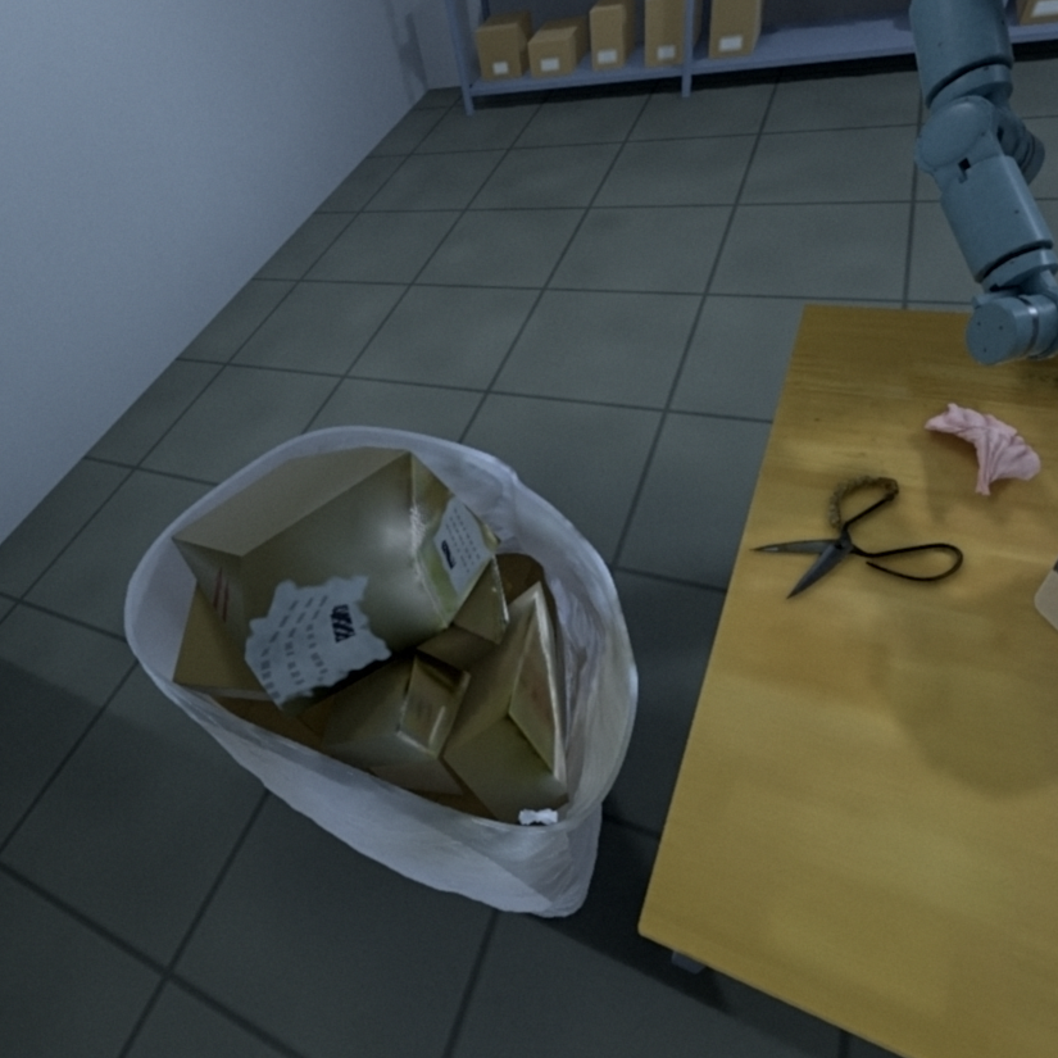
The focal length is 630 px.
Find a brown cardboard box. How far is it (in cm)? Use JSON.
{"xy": [512, 714], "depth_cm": 61.5}
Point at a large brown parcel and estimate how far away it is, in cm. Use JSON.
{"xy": [358, 552], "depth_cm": 62.5}
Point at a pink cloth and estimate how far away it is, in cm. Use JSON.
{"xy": [995, 440], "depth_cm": 70.0}
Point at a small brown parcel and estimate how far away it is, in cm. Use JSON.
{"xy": [368, 720], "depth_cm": 65.4}
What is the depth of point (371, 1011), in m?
1.187
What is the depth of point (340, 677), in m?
0.671
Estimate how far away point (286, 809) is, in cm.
145.3
